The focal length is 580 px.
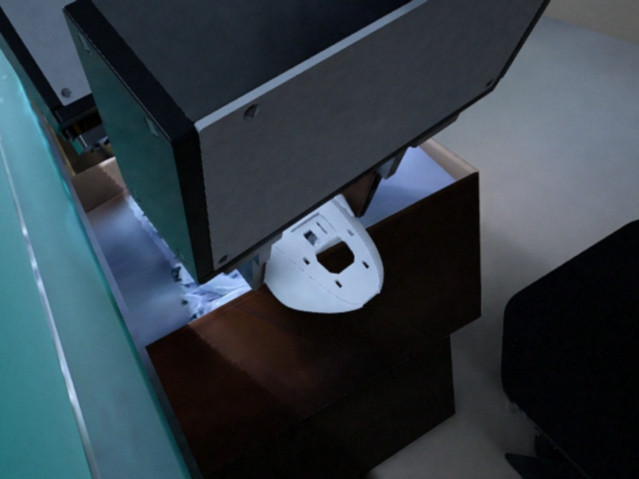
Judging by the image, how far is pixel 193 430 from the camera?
737mm

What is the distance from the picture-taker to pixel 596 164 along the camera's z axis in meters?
1.60

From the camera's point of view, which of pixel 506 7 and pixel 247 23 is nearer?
pixel 247 23

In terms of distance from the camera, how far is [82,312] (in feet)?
1.52

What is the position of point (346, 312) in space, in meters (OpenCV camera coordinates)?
(0.035, 0.095, 0.757)

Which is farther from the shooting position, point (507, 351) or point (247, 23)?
point (507, 351)

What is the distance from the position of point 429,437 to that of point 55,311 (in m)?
0.85

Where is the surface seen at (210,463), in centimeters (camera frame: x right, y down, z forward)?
(-14.9, 30.6, 79.3)

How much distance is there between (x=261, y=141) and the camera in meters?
0.14

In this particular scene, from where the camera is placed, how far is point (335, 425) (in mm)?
955

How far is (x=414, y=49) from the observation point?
15.3 centimetres

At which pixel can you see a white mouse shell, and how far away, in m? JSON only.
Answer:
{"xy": [308, 289], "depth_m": 0.273}

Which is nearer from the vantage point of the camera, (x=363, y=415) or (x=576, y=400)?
(x=576, y=400)

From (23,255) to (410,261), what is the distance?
1.490 ft

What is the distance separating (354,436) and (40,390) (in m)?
0.68

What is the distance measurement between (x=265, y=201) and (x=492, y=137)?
1.72 m

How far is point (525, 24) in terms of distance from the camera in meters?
0.20

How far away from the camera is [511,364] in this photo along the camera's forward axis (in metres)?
0.86
